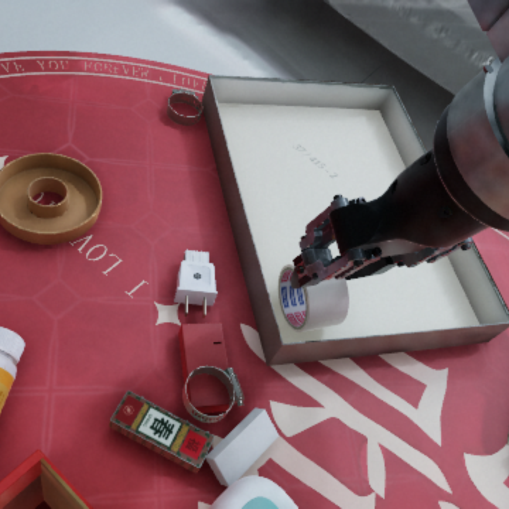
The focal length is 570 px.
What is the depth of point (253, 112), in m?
0.591
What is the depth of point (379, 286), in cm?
50.3
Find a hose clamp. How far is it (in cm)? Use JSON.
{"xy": [187, 96], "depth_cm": 56.8}
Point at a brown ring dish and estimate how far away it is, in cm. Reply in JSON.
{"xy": [57, 168], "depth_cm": 48.6}
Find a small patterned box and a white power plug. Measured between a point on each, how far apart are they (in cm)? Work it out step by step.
Small patterned box: pixel (176, 440), depth: about 37.3 cm
White power plug: pixel (191, 283), depth: about 43.6 cm
Difference across the image: about 10.0 cm
Depth difference = 43.6 - 37.3 = 6.3 cm
Straight-line distance = sqrt(difference across the image^2 + depth difference^2) = sqrt(10.0^2 + 6.3^2) = 11.8 cm
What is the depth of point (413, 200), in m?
0.284
